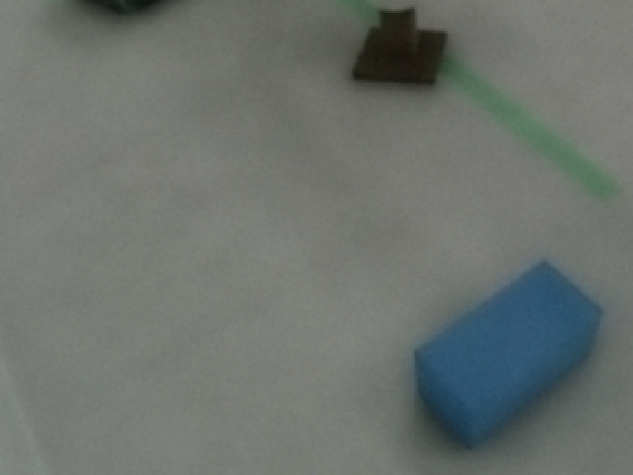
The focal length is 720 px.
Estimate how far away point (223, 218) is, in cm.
43.1
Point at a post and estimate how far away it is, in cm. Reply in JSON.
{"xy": [383, 60], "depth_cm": 50.8}
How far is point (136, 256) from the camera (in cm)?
41.6
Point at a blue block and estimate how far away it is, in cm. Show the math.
Location: (546, 343)
Edge pixels: (431, 408), (582, 292)
Size in pixels = √((582 - 431)² + (408 - 292)²) = 190 px
Physical size ≈ 8.8 cm
Distance from the camera = focal length × physical size / size in pixels = 720 × 8.8 / 190 = 33.3 cm
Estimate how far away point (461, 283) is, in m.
0.383
